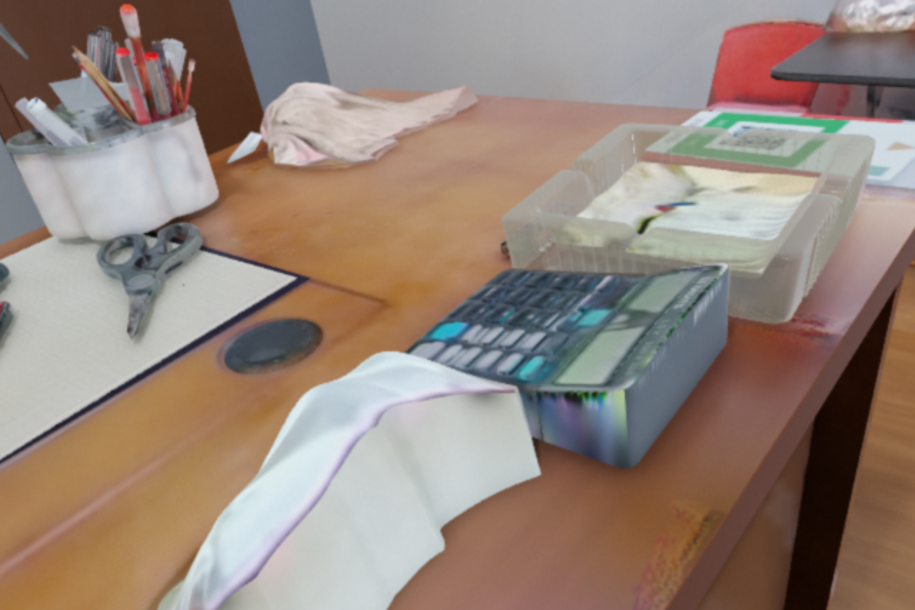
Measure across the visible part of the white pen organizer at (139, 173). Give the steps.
True size ~ 15.0 cm
Edges: (28, 190), (201, 139)
Apparent size = sqrt((201 - 28)**2 + (190 - 139)**2) = 180 px
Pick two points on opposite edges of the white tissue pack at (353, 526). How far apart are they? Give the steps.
True size ~ 8.4 cm
Edges: (271, 447), (409, 579)
Apparent size = sqrt((409 - 271)**2 + (579 - 447)**2) = 191 px
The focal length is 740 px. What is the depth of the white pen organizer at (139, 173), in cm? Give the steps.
Distance from the camera = focal length * true size / apparent size = 740 * 15.0 / 180 = 61.7 cm
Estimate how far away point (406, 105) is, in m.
0.83
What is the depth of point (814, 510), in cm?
80.8
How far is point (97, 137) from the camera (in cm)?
62.7
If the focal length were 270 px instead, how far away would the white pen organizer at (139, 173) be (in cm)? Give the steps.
Distance from the camera = focal length * true size / apparent size = 270 * 15.0 / 180 = 22.5 cm
